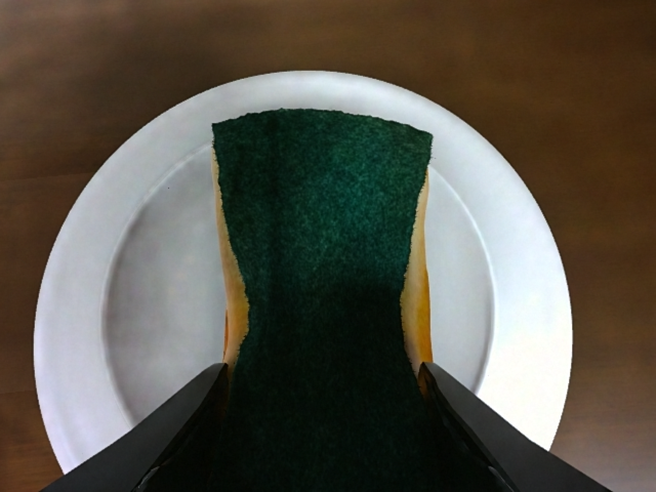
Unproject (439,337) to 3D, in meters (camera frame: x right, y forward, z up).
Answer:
(0.033, 0.125, -0.027)

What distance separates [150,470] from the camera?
0.06 meters

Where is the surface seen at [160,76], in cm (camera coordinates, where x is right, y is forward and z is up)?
(-8.0, 20.0, 8.1)

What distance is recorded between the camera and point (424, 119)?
0.476 ft

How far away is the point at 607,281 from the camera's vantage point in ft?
0.55

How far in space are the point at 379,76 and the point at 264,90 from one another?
0.07 m

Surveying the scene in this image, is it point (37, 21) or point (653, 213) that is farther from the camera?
point (37, 21)

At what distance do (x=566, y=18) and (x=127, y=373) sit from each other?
24.8 centimetres

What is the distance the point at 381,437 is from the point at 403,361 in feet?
0.05

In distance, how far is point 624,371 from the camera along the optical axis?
6.16 inches

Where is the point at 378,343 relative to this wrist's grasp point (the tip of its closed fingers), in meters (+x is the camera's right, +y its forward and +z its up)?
(0.011, -0.010, 0.012)

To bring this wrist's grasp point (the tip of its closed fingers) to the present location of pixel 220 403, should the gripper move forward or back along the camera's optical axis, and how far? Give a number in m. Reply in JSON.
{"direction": "back", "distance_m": 0.017}

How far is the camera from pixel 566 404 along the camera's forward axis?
153 mm

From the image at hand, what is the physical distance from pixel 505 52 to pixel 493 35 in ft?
0.04

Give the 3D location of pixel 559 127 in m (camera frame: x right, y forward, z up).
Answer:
(0.105, 0.189, 0.054)

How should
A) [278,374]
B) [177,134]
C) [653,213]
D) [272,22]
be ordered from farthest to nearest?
1. [272,22]
2. [653,213]
3. [177,134]
4. [278,374]

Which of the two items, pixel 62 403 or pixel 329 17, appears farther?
pixel 329 17

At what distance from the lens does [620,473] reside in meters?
0.15

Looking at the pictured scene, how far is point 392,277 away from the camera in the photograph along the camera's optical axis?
3.65 inches

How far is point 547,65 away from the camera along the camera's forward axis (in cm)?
20.0

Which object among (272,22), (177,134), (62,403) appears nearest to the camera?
(62,403)

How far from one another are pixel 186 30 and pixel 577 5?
197 millimetres

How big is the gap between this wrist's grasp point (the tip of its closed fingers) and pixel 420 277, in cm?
3.7

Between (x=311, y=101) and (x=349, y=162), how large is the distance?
6.5 cm

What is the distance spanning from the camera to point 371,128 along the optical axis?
96mm

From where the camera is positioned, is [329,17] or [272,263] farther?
[329,17]

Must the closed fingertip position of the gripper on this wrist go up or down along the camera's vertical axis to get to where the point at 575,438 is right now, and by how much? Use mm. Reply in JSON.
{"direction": "down", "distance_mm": 37}
